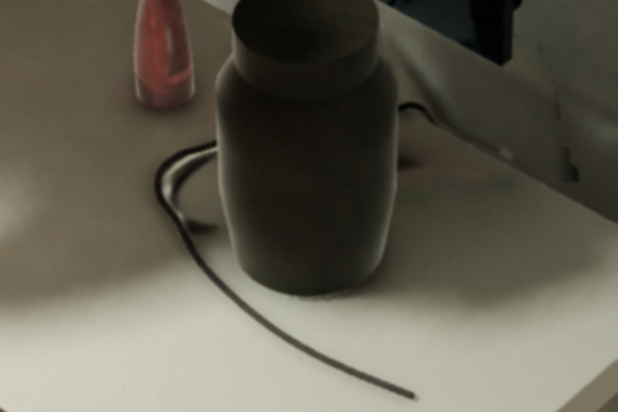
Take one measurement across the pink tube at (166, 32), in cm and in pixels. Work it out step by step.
Physical size ≈ 3.4 cm
Endpoints: (135, 32), (187, 32)
Apparent size = 187 − 135 = 52 px
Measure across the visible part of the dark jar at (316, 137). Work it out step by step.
Physical size ≈ 10.2 cm
Endpoints: (217, 137), (396, 137)
Apparent size = 396 − 217 = 179 px
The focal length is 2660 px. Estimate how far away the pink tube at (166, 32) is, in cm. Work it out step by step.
Depth = focal length × physical size / apparent size = 2660 × 3.4 / 52 = 173.9 cm
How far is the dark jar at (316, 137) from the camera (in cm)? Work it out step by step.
Depth = focal length × physical size / apparent size = 2660 × 10.2 / 179 = 151.6 cm
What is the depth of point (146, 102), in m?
1.71
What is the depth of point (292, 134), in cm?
147.9
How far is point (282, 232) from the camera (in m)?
1.53
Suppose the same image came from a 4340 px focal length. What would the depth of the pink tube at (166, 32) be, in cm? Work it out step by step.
Depth = focal length × physical size / apparent size = 4340 × 3.4 / 52 = 283.8 cm
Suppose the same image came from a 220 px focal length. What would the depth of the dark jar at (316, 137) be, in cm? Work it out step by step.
Depth = focal length × physical size / apparent size = 220 × 10.2 / 179 = 12.5 cm
